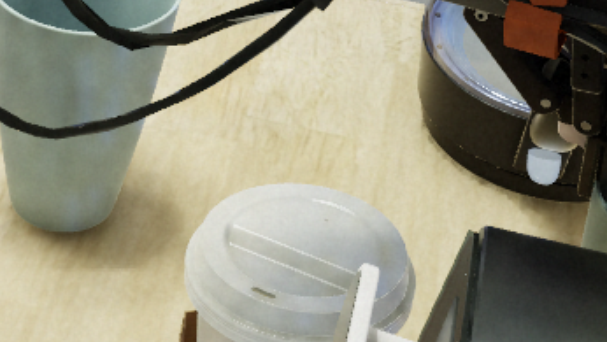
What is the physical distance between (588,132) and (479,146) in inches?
8.34

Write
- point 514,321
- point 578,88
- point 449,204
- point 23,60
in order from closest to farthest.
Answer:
point 514,321
point 578,88
point 23,60
point 449,204

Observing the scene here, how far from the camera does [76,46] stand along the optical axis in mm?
716

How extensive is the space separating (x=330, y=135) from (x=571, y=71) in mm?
251

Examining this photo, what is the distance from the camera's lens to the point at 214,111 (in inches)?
35.72

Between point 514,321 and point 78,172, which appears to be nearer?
point 514,321

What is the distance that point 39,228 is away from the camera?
2.638 ft

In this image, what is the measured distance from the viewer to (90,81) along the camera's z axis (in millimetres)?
731

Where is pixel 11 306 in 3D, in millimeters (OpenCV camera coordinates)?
(-134, 62, 758)

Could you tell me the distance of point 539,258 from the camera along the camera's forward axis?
0.514 metres

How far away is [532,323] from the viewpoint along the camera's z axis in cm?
48.9

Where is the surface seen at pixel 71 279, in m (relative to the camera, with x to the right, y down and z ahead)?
(-0.110, 0.051, 0.779)

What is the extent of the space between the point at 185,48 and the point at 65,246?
0.638 feet

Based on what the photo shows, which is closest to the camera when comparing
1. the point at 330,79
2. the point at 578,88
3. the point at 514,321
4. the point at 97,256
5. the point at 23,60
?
the point at 514,321

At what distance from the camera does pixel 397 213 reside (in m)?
0.862

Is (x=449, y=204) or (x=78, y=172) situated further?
(x=449, y=204)

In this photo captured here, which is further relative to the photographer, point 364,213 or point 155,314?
point 155,314

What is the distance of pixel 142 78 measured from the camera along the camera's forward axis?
0.748m

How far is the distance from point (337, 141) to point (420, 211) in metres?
0.068

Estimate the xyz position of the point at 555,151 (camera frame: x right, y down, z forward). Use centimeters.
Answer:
(13.0, -1.0, 85.4)

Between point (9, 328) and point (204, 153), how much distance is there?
0.566ft

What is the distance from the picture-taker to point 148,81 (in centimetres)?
75.5

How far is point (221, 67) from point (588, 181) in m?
0.221
